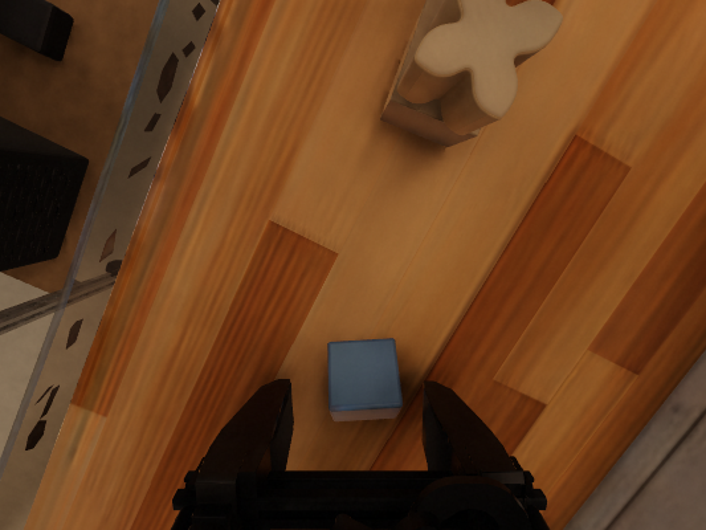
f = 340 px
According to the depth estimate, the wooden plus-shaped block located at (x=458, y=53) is seven centimetres from the camera.
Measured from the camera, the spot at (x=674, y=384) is sixteen centimetres away.
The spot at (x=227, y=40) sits twelve centimetres from the camera.
